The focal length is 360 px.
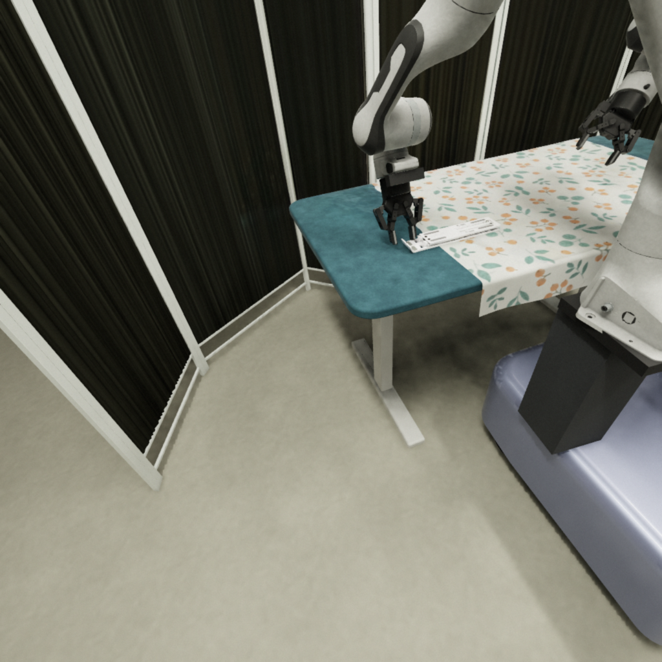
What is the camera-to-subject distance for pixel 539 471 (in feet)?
3.412

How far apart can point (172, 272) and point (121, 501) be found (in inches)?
34.08

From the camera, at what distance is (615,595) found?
890 millimetres

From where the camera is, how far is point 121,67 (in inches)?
42.44

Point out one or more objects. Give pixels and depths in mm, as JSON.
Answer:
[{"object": "white stand", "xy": [445, 236], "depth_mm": 984}]

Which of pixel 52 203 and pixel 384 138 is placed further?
pixel 52 203

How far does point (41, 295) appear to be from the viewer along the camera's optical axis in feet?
2.961

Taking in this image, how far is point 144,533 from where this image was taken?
1218 millimetres

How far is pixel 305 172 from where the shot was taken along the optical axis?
5.577 feet

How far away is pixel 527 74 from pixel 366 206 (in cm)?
107.2

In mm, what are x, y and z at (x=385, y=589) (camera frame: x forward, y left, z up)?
(1034, -155, -732)

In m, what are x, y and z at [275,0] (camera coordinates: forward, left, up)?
(1.310, 0.201, 1.189)

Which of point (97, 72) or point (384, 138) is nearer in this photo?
point (384, 138)

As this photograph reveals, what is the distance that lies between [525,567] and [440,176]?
129.2cm

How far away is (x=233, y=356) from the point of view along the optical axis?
1811 mm

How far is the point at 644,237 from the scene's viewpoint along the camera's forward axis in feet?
1.918

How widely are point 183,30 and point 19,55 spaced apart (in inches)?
20.17

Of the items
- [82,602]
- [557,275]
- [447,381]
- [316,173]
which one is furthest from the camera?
[316,173]
